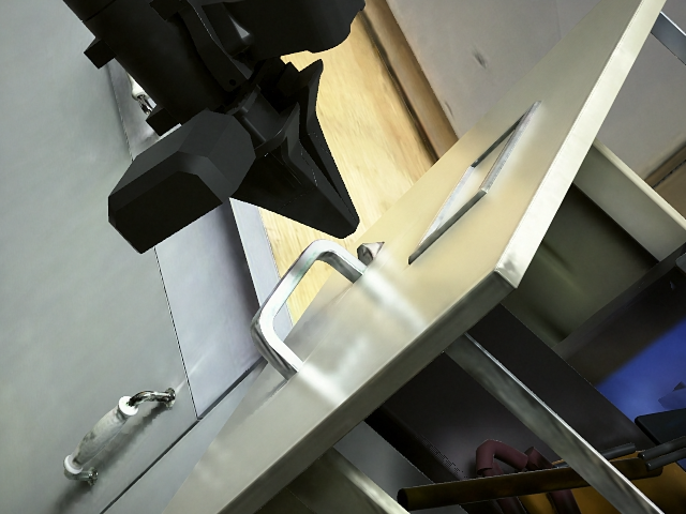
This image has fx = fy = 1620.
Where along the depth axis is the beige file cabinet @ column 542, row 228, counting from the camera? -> 56.0 cm
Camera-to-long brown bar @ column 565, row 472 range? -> 74.3 cm
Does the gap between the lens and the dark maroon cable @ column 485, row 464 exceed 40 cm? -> Yes
